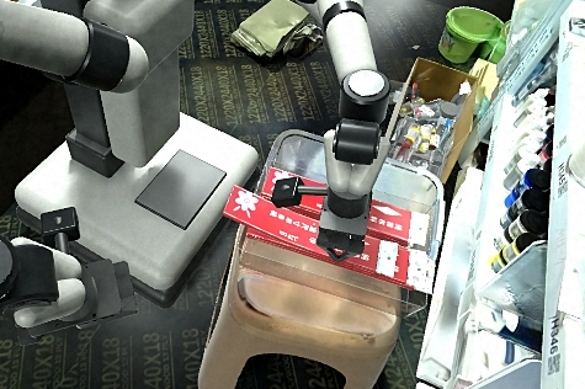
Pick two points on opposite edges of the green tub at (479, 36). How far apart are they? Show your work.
Real span ≈ 24.2 cm
Edge pixels: (463, 65), (477, 8)
Span in the image = sqrt((477 - 463)^2 + (65 - 8)^2) = 59 px
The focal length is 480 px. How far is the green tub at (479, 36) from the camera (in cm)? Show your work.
Distance = focal length * real span / span in the image = 480 * 24.2 / 59 = 196.9 cm
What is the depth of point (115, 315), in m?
0.561
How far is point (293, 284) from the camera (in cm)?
78.1
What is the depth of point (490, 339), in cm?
86.3
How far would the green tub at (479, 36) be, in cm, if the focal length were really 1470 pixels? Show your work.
Distance = focal length * real span / span in the image = 1470 * 24.2 / 59 = 602.9 cm
